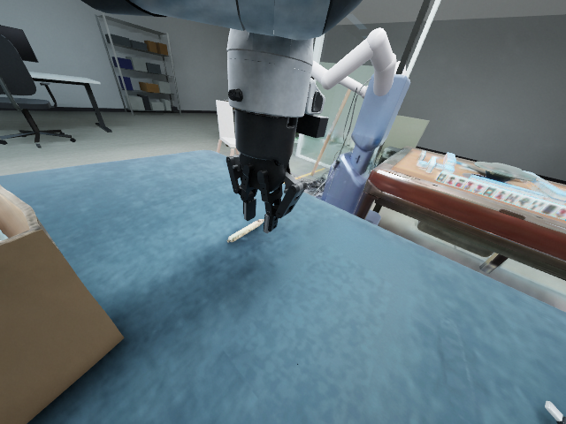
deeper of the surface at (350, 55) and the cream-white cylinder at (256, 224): The surface at (350, 55).
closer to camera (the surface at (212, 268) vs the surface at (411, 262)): The surface at (212, 268).
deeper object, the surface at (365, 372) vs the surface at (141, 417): The surface at (365, 372).
